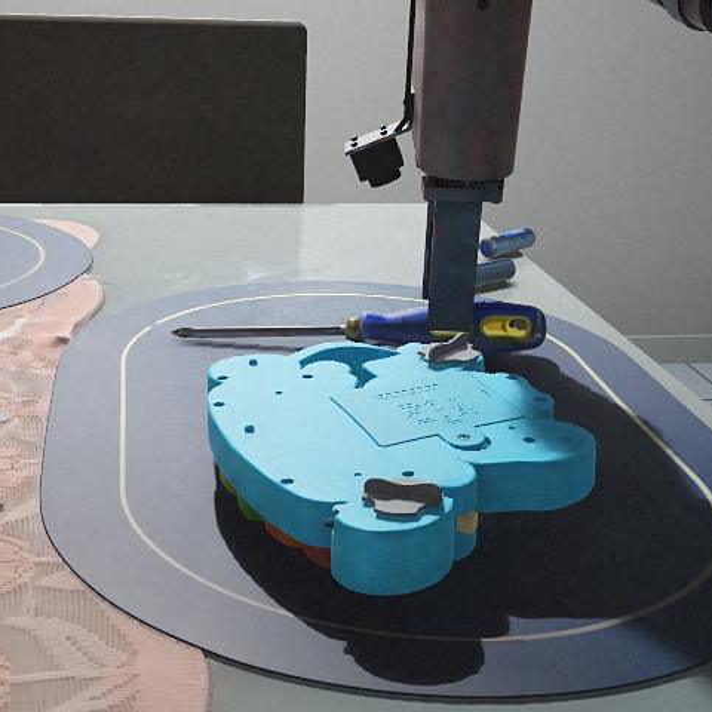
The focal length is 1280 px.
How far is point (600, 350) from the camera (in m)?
0.700
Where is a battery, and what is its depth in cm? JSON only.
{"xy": [500, 267], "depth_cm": 82.3}
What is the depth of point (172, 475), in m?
0.526
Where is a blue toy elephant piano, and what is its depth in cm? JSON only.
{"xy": [370, 508], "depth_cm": 42.4}
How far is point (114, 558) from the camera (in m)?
0.457
